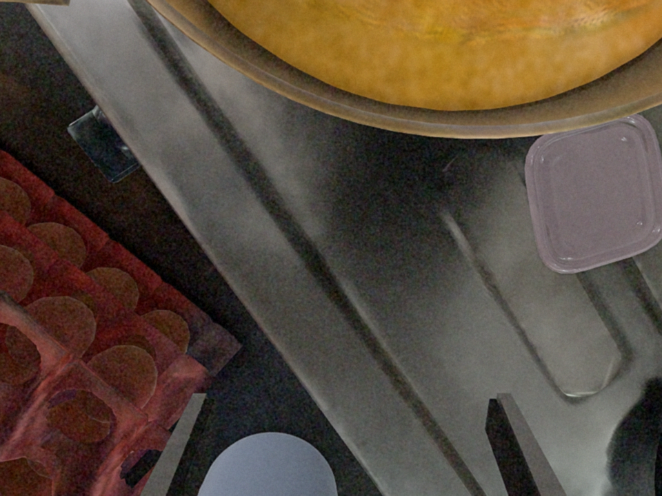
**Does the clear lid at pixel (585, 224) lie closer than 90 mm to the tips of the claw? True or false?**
False.

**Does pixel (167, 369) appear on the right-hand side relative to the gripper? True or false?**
False.

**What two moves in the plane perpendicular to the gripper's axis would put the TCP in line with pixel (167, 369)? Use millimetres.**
The gripper should go 117 mm left and 89 mm down.

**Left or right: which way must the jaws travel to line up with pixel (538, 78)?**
Right, judging by the image.

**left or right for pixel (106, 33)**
Left!

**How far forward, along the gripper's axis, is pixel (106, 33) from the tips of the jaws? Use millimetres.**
Around 146 mm to go.

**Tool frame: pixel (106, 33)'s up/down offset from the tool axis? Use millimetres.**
About 108 mm up.

